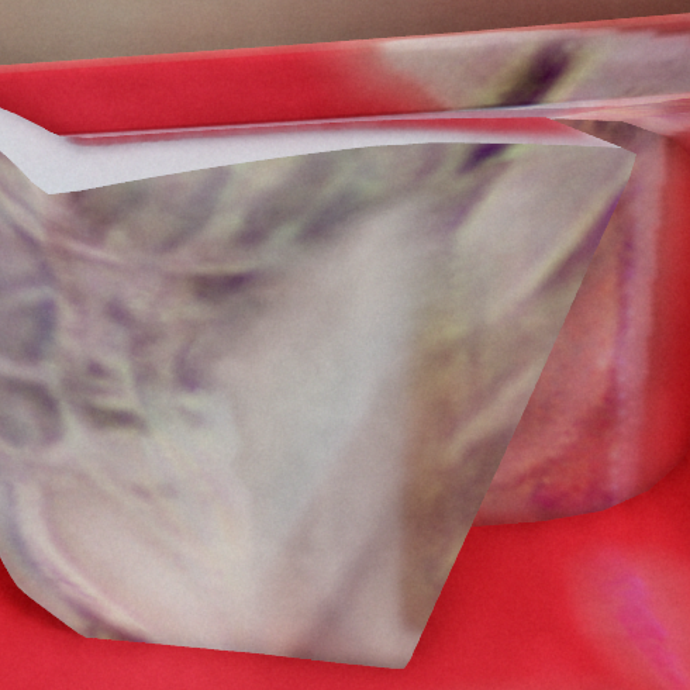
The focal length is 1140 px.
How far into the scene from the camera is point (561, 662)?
0.214 metres

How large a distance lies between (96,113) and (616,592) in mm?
133

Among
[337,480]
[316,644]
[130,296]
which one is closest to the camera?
[130,296]

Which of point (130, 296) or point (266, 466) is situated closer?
point (130, 296)

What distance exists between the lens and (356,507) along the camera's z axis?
0.203m

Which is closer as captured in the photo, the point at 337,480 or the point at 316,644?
the point at 337,480

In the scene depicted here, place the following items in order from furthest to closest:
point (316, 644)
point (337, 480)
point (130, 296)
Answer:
point (316, 644) > point (337, 480) > point (130, 296)

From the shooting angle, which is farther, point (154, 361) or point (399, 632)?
point (399, 632)

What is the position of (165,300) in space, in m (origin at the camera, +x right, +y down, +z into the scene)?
(-0.027, -0.007, 0.171)

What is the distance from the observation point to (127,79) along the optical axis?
16.3 cm

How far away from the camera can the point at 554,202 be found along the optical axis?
0.558ft

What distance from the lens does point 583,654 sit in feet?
0.703

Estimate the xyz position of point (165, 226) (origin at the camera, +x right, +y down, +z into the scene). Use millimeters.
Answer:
(-24, -16, 150)

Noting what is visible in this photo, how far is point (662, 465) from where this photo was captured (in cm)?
23.1

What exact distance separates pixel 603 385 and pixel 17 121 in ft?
0.405

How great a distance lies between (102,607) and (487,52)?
0.138 meters

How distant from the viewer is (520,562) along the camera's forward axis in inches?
9.11

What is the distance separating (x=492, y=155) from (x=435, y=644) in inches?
4.10

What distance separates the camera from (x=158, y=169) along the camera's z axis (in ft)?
0.482

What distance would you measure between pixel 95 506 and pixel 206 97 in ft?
0.291

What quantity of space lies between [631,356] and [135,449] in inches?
3.80

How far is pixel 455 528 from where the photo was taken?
0.204 meters

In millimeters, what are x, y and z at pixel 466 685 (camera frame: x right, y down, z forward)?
(22, 63, 214)
